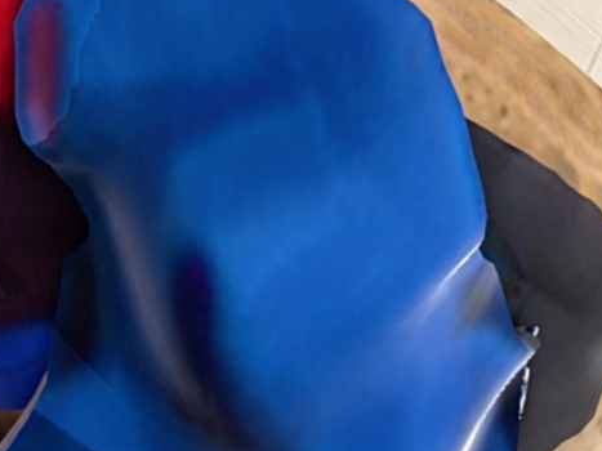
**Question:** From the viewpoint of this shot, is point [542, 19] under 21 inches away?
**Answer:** Nope

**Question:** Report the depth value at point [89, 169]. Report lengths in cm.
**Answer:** 6.9 centimetres

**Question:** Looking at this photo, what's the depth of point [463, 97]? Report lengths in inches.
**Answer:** 5.2 inches

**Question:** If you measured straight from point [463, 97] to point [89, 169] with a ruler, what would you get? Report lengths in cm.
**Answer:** 9.4 centimetres

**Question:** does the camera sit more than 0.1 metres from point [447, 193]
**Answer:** Nope

